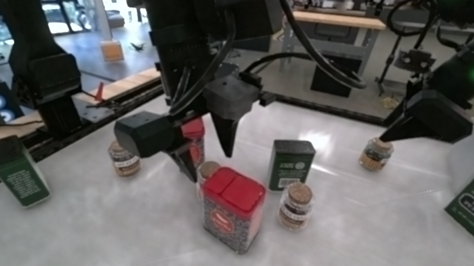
Q1. Guess how far the red lidded tin located at (239,226) is from the lens. [cm] A rough figure will do.
A1. 23 centimetres

Q2. What is the true length of the small spice jar located at (297,199), not its size in pixels? [cm] A rough figure will do.
A2. 6 centimetres

